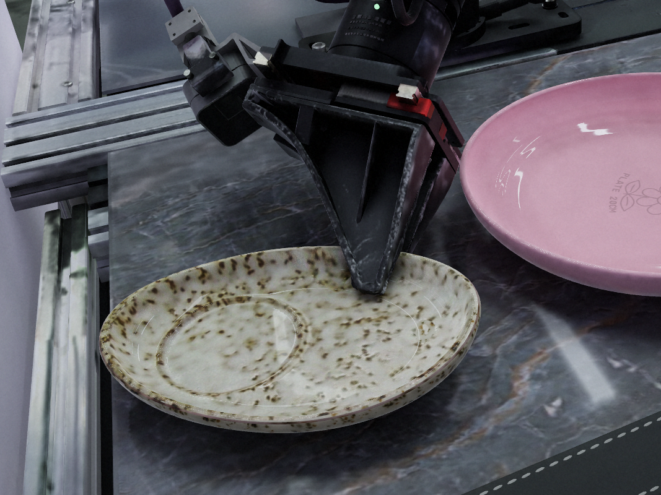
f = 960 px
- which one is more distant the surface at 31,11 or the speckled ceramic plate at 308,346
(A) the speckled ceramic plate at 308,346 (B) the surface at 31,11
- B
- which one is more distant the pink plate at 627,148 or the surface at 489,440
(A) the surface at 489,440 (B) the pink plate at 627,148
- B
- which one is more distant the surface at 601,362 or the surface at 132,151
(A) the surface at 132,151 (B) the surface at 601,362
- A
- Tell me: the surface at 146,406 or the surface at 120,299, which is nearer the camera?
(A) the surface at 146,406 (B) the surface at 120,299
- A
